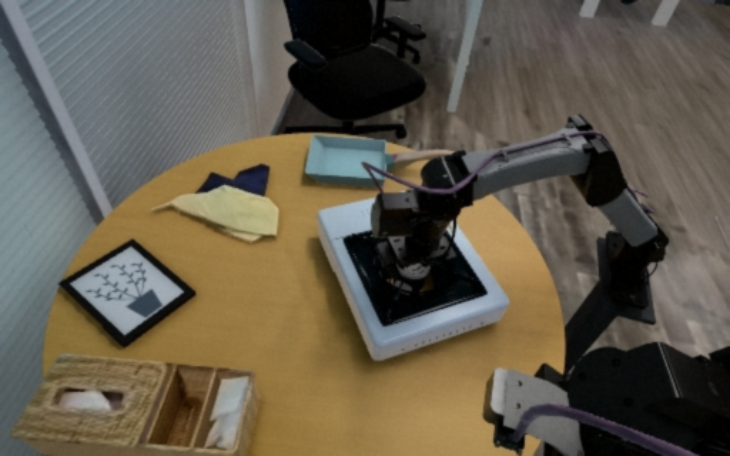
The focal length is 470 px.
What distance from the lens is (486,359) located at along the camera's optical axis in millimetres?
861

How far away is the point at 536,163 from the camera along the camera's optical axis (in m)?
0.69

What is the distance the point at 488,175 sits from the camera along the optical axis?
68.1cm

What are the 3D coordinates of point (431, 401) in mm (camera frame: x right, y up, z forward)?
(114, -298, 801)

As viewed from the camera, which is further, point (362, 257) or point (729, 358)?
point (362, 257)

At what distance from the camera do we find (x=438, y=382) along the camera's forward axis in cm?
82.5

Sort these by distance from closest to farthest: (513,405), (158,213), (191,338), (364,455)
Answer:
(513,405), (364,455), (191,338), (158,213)

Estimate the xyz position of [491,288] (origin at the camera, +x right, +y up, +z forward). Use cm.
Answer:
(23.7, -11.4, 87.4)

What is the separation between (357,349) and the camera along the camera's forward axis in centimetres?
85.9

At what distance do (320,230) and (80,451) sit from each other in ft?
1.81

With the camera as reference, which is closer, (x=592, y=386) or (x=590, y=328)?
(x=592, y=386)

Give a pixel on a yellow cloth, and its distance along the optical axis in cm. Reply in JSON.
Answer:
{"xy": [211, 207], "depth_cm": 105.9}

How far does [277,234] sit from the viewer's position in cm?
104.0

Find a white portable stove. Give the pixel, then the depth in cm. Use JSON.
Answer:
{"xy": [351, 213], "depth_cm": 98.6}

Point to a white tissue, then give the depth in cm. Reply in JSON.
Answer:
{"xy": [225, 438], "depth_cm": 67.0}

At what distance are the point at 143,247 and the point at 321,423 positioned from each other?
1.773 ft

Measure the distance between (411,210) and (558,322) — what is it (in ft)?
1.43

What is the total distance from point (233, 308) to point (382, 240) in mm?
323

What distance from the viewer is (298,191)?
1140mm

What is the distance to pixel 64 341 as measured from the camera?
2.737 ft
